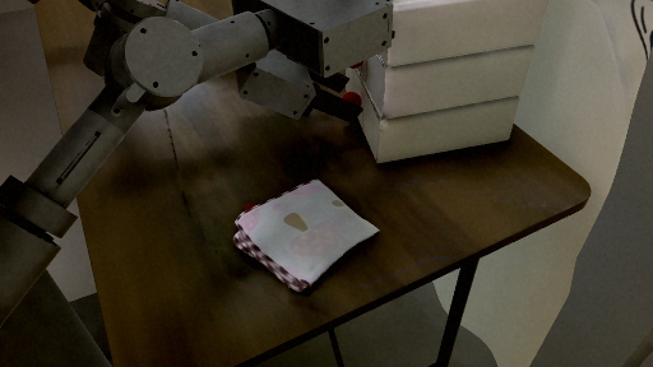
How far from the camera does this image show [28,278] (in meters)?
0.337

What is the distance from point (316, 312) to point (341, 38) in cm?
27.8

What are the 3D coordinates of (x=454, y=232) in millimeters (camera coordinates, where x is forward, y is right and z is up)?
(613, 152, -58)

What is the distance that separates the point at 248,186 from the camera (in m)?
0.678

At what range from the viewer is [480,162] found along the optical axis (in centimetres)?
70.1

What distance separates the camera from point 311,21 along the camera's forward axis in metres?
0.442

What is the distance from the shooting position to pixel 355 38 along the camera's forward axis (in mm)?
454

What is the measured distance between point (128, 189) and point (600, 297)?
4.158 feet

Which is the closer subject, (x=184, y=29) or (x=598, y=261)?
(x=184, y=29)

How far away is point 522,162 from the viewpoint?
699 millimetres

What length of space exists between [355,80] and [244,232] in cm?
28.7

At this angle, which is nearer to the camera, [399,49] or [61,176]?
[61,176]

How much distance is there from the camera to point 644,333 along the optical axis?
131.8 cm

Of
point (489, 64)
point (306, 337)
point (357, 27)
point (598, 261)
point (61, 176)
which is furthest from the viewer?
point (598, 261)

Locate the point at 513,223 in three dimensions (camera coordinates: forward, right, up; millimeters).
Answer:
(621, 225, -48)

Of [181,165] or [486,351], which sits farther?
[486,351]

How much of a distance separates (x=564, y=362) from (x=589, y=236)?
0.448 metres

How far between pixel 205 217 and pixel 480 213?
339mm

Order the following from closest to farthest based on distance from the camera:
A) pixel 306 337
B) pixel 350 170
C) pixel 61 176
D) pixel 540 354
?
pixel 61 176 < pixel 306 337 < pixel 350 170 < pixel 540 354

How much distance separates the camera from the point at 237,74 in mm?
631

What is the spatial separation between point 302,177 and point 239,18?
10.91 inches

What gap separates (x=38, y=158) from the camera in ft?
6.143

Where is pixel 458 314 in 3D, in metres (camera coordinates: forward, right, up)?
(0.916, 0.234, -0.232)
